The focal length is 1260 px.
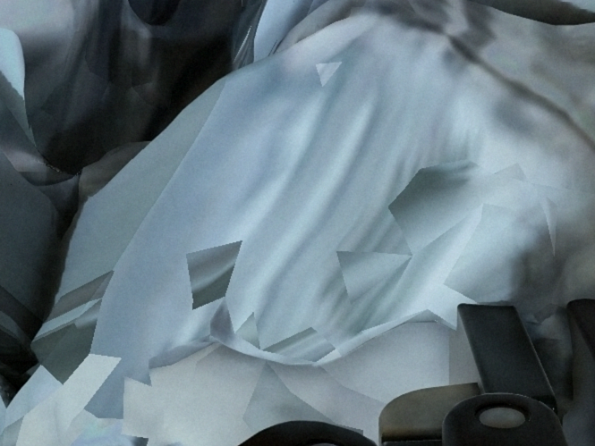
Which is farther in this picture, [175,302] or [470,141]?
[175,302]

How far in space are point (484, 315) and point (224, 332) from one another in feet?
0.13

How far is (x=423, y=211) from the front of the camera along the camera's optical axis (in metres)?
0.16

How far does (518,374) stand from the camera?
0.456ft

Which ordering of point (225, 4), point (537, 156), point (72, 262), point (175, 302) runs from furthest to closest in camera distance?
point (225, 4), point (72, 262), point (175, 302), point (537, 156)

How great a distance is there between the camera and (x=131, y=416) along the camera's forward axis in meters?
0.19

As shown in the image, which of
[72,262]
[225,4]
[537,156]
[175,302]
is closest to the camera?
[537,156]

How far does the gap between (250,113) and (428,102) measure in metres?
0.03

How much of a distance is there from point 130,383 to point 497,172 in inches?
2.59

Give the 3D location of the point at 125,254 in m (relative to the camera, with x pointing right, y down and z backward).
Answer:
(-0.024, 0.004, -0.181)

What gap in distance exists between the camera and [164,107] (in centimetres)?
26.9

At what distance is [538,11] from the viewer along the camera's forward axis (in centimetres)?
18.3

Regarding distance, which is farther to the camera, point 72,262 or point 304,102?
point 72,262

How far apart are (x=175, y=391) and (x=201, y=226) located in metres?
0.03

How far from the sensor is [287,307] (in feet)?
0.56

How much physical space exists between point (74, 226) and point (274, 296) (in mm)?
48

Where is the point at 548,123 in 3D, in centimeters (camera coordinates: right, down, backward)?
(3.2, -1.3, -15.8)

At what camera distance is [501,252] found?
6.12 inches

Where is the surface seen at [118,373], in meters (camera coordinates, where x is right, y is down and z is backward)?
(-0.026, 0.022, -0.186)

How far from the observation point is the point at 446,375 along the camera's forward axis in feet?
0.59

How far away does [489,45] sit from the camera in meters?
0.17
